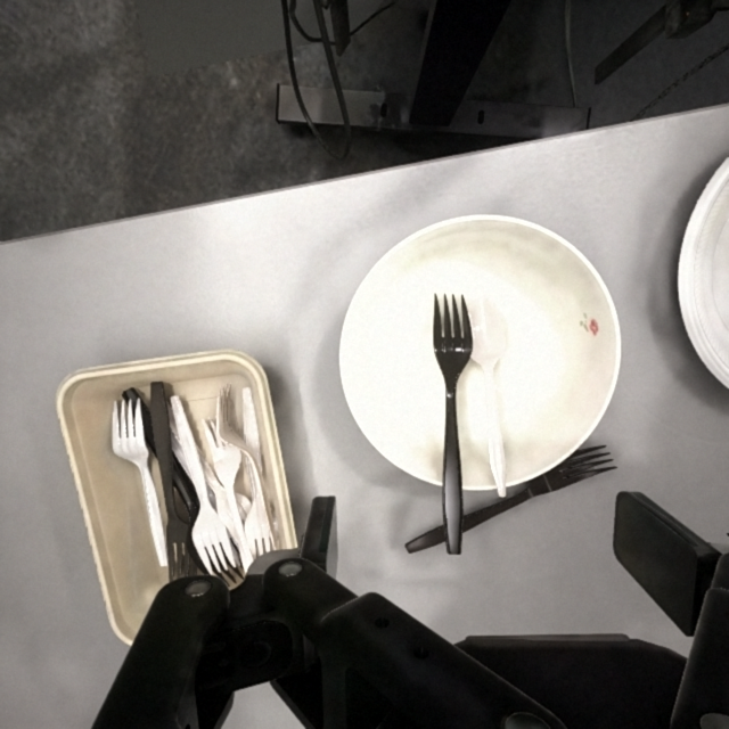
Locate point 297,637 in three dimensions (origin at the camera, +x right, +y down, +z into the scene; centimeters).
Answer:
(-1.4, 5.7, 10.3)

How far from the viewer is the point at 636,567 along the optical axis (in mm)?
140

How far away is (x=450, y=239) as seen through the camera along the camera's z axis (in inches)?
12.98

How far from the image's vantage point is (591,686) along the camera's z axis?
0.252 ft

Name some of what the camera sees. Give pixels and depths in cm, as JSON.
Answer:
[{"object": "white plastic fork", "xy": [214, 534], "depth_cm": 38.1}, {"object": "white plastic spoon", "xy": [491, 320], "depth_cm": 36.8}, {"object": "black plastic fork", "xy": [451, 349], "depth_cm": 33.7}]

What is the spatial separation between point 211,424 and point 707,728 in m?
0.37

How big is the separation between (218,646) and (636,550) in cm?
11.4

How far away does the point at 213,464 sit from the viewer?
403 millimetres

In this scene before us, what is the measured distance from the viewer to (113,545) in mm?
378

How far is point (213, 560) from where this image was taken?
0.39 m

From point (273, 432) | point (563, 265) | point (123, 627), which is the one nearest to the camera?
point (563, 265)

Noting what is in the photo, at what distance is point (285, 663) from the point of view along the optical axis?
0.337 ft

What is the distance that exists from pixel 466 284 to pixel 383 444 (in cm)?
13.4

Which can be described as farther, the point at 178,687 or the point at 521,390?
the point at 521,390

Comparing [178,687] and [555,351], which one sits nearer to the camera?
[178,687]

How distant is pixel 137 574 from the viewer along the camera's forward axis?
39.6cm

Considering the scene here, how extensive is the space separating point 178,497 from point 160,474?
0.02m

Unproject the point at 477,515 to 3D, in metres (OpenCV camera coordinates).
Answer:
(0.092, 0.123, 0.400)
